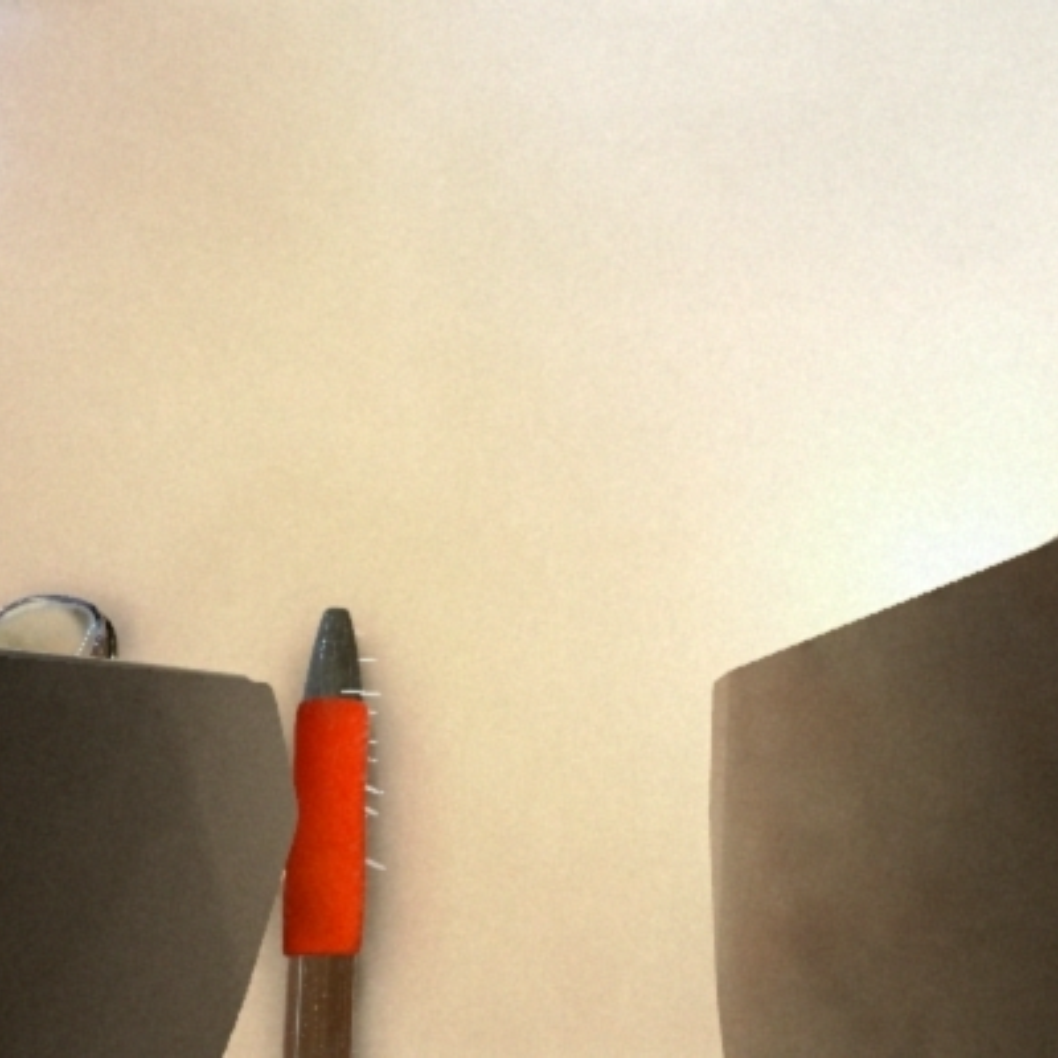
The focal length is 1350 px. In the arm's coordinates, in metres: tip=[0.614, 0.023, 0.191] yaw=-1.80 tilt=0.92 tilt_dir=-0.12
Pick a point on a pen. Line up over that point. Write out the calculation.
Pen: at (331, 884)
Spot straight below the gripper: (708, 884)
Offset right in the image ≈ -0.056 m
Offset up in the image ≈ 0.000 m
Image right, in the arm's axes = (cos(yaw), sin(yaw)) = (cos(-1.80), sin(-1.80)) = (-0.227, -0.974)
Image up, in the arm's axes = (-sin(yaw), cos(yaw)) = (0.974, -0.227)
Move = offset right * image right + offset up * image up = -0.056 * (-0.227, -0.974) + 0.000 * (0.974, -0.227) = (0.013, 0.055) m
Goal = tip + move = (0.614, 0.023) + (0.013, 0.055) = (0.627, 0.078) m
Length of the move = sqrt(0.013^2 + 0.055^2) = 0.057 m
Lined up before the move (within 0.02 m)? 0.057 >= 0.02, so no
